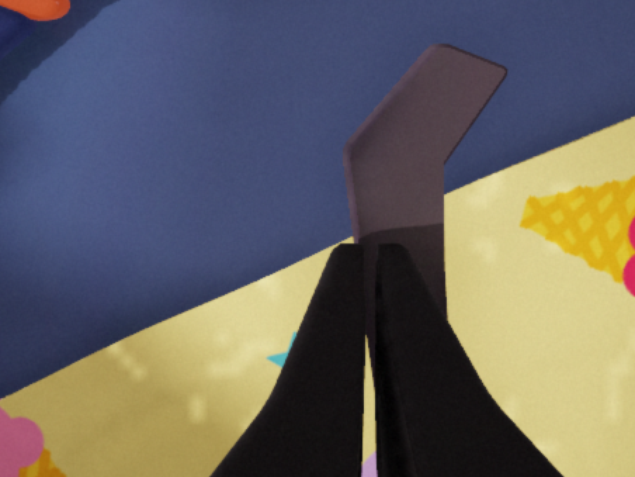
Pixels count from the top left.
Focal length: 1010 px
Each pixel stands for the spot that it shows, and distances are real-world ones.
<question>Give an estimate of the distance between the spot at pixel (309,404) and the spot at pixel (187,85).</question>
<answer>0.100 meters</answer>
<question>Out of the spot at pixel (9,137) and the spot at pixel (309,404), which is closer in?</question>
<answer>Going with the spot at pixel (309,404).</answer>
<question>In this image, which is closer: the spot at pixel (333,455) or the spot at pixel (135,138)?</question>
<answer>It looks like the spot at pixel (333,455) is nearer.</answer>
<question>Depth to the spot at pixel (187,85), please.</question>
<answer>Depth: 0.172 meters.</answer>
